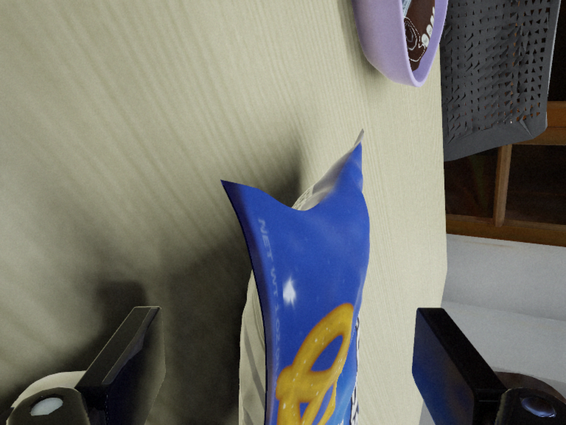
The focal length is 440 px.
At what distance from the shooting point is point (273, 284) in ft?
0.311

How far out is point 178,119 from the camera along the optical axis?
0.421 feet

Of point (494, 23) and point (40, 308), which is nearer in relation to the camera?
point (40, 308)

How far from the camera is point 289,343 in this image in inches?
4.06

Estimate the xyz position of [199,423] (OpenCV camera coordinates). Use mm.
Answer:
(-29, 74, 152)

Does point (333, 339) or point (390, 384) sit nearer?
point (333, 339)

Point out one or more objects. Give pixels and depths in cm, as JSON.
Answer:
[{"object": "blue snack bag", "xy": [315, 380], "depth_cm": 11.6}]

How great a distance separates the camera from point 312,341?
11.0 cm

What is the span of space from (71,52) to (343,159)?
9.3 cm

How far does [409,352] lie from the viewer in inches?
21.32

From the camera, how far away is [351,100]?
0.861 ft

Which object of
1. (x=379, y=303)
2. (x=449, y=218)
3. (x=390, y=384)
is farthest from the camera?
(x=449, y=218)

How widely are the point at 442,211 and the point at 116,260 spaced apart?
2.188 feet

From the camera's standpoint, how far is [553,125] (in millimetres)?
1139

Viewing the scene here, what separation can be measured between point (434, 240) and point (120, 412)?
2.043 ft

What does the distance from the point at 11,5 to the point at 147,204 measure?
5.5 cm

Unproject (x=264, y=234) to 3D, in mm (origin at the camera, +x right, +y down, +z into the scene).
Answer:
(-4, 5, 93)

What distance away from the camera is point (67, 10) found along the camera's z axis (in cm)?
9.4
